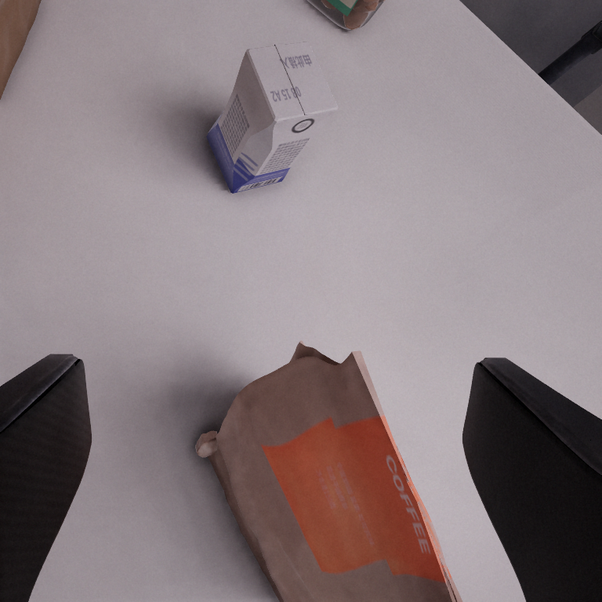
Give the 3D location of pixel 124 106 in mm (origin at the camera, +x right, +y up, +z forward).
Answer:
(-119, 131, 421)

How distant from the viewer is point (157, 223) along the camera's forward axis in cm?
40.7

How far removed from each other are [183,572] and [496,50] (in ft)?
1.67

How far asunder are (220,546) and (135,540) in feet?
0.16

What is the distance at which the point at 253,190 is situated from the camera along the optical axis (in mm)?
440

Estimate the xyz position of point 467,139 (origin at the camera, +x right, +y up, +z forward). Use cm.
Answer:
(14.2, 13.8, 53.1)

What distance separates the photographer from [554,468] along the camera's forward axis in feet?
0.30

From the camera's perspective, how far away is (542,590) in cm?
9.6

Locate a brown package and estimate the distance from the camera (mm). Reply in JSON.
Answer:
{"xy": [332, 466], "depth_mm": 277}

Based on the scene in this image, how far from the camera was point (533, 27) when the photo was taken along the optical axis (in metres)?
0.84

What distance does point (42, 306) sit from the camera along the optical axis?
1.202 feet

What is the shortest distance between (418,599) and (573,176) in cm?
43.7

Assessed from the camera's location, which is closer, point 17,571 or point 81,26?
point 17,571

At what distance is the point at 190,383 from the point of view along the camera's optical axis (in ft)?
1.27

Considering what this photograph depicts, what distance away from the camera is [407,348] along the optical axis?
452 millimetres

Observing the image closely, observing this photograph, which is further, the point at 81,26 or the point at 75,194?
the point at 81,26

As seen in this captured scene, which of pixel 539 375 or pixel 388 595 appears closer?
pixel 388 595

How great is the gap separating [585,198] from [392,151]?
200mm
